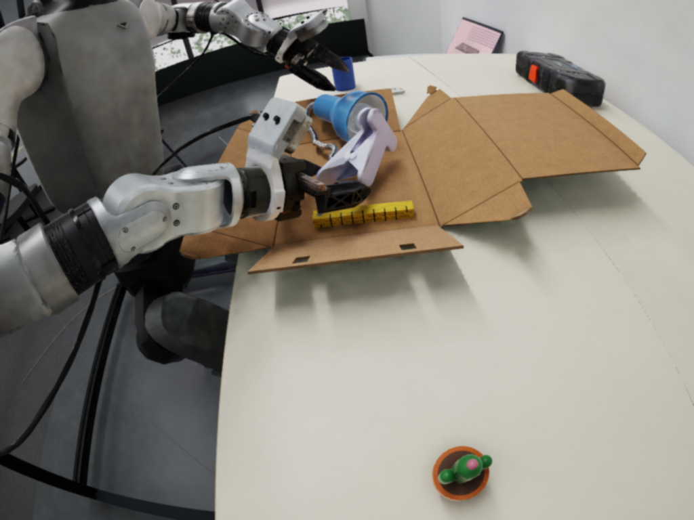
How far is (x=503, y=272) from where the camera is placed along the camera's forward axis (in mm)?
302

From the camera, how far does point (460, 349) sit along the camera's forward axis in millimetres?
256

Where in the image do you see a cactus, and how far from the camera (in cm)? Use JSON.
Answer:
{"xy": [457, 475], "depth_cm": 15.2}

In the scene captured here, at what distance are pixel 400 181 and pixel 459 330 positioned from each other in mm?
222

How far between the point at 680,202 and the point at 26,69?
787mm

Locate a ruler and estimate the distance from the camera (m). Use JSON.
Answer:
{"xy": [400, 211], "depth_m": 0.361}

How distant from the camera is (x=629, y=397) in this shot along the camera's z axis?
0.191 meters

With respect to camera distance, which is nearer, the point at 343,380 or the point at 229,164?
the point at 343,380

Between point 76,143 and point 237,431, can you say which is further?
point 76,143

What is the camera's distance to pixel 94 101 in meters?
0.244

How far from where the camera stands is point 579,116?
1.279 ft

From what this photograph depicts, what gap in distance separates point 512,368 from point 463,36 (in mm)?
1550

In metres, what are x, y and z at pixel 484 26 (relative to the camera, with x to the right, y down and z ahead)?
(0.572, -0.973, 1.093)

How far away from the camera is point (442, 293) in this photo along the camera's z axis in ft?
0.974

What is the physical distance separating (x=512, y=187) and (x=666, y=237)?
242 mm

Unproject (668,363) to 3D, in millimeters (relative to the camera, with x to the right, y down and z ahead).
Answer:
(291, 94, 197)

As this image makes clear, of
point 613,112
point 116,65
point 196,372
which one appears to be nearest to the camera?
point 116,65

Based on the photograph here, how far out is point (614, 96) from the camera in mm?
580

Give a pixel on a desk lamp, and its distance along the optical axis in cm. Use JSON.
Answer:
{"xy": [368, 126], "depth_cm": 40.1}

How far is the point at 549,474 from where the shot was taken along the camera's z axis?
17.2cm
